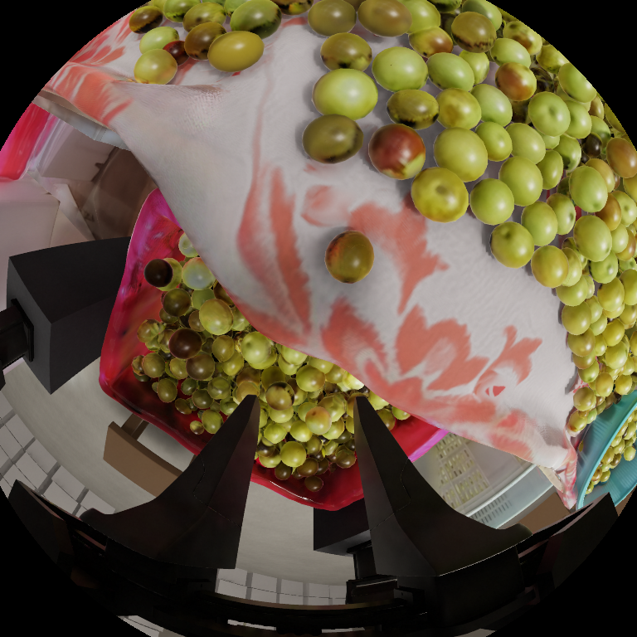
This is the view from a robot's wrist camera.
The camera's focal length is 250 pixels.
The depth of the round fruit located at (340, 258) is 11.8 cm.
Of the point at (470, 450) and the point at (63, 302), the camera is farther from the point at (470, 450).
distance from the point at (581, 391) to the round fruit located at (340, 258) is roughly 32.7 cm
The distance from the camera to the point at (456, 521) comes out to 4.0 cm.
